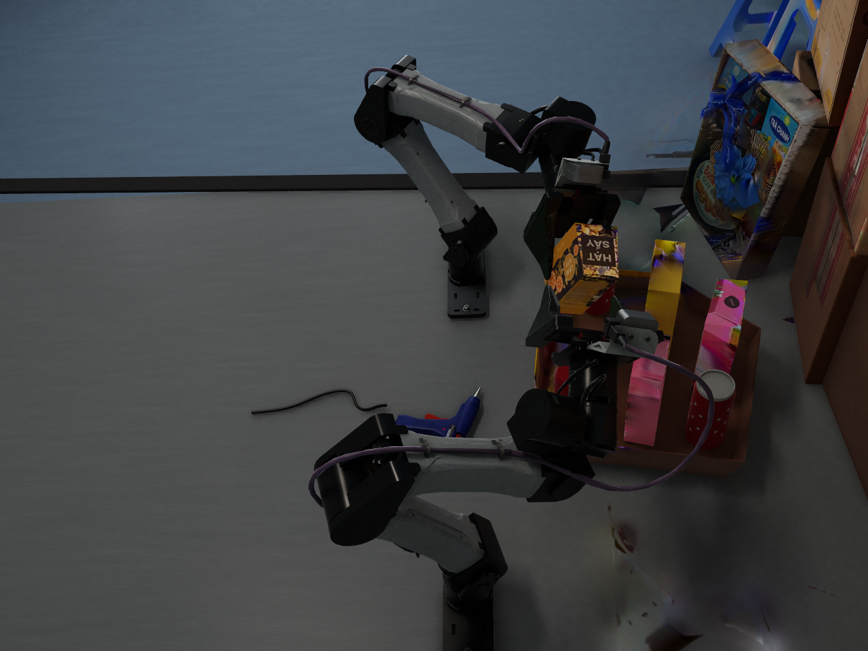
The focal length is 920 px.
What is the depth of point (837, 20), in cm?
135.6
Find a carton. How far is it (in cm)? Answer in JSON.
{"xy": [822, 275], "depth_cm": 139.9}
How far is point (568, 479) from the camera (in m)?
1.059
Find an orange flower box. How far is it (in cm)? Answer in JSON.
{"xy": [588, 257], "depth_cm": 120.0}
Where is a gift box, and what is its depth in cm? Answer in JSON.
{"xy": [759, 192], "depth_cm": 155.2}
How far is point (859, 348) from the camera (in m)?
1.316
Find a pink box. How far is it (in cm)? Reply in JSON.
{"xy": [730, 298], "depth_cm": 134.7}
